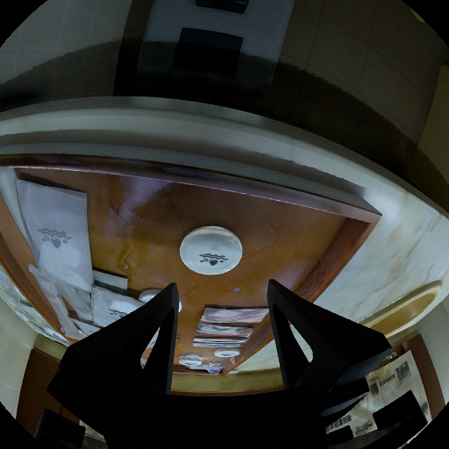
How far is the frosted white packet seen at column 62, row 244 from where the fingertips are?
0.131 m
In the wrist camera image, what side-to-side and up-down translation aligns the tool tip with the translucent packet seen at column 13, row 297?
left 0.400 m, down 0.127 m
How much reach is still needed along the approach axis to get level with the translucent packet seen at column 13, row 297?
0.054 m
how much to move the arm left or right and up or down so it lines up with the frosted packet seen at column 44, row 284
left 0.222 m, down 0.053 m
gripper pushed 0.073 m where it points... still short of the frosted packet seen at column 44, row 284? Reply YES or NO.
NO
How much reach is still needed along the approach axis to get level with the spot at pixel column 315, row 248?
0.036 m
What's the approach distance from the fingertips to the spot at pixel column 115, row 206?
0.023 m
